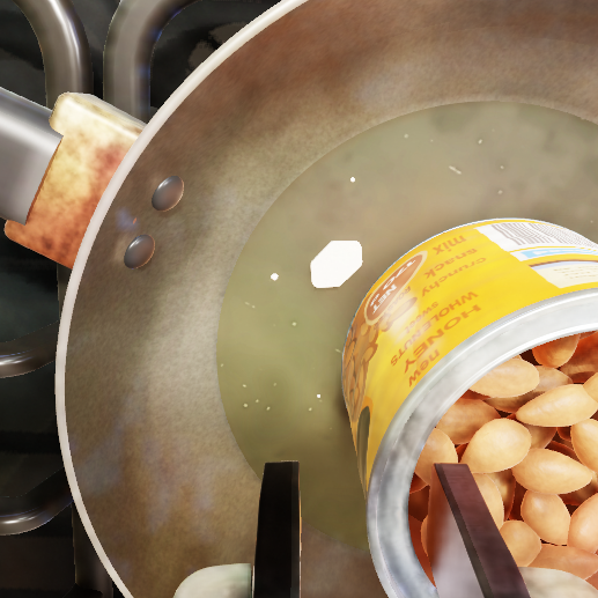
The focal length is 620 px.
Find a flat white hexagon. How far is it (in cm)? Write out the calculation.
Pixel: (337, 266)
Edges: (311, 264), (362, 264)
Size in pixels = 362 - 311 = 51 px
Real size ~ 1.3 cm
Distance = focal length * real size / size in pixels = 620 * 1.3 / 51 = 15.8 cm
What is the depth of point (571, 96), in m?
0.149
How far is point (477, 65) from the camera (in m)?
0.143
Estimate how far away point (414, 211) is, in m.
0.160
